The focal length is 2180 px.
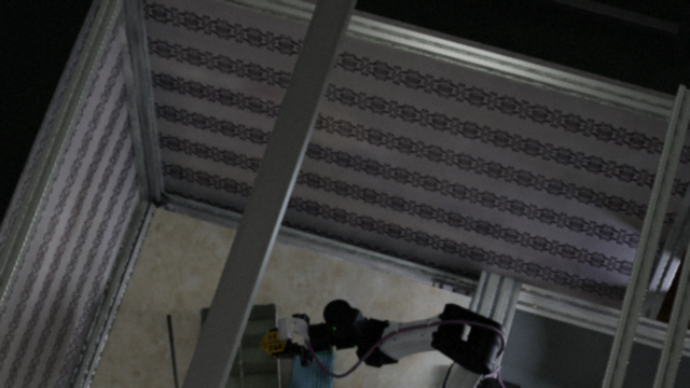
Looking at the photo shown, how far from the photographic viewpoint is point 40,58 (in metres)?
5.67

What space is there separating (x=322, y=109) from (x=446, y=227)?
463mm

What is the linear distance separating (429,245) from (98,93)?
892 mm

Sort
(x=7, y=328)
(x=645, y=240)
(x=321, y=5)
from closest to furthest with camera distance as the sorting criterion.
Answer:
(x=321, y=5) → (x=645, y=240) → (x=7, y=328)

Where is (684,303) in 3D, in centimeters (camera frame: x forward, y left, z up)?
(358.0, -55.8, -18.0)

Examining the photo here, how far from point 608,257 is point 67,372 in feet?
3.68

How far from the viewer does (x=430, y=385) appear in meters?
4.49

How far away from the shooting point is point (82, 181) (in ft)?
13.44

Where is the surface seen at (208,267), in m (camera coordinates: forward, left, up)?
(4.582, 0.287, -0.155)

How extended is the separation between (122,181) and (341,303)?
0.55 metres

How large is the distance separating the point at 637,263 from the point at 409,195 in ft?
3.03

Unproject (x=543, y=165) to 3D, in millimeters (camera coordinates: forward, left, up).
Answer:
(4095, -374, 54)

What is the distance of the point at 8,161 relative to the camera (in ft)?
18.17

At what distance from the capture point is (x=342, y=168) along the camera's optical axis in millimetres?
4362

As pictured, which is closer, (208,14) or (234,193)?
(208,14)

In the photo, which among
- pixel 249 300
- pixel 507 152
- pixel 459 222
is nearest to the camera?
pixel 249 300

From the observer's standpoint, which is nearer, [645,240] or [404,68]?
[645,240]

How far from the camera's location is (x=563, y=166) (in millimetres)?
4076

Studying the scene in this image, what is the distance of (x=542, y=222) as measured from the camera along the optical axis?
4314mm

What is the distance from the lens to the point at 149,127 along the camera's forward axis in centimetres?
434.1

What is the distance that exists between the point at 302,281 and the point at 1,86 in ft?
4.59

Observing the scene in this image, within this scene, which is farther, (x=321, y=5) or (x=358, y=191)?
(x=358, y=191)

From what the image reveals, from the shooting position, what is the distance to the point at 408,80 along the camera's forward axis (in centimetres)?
395.2
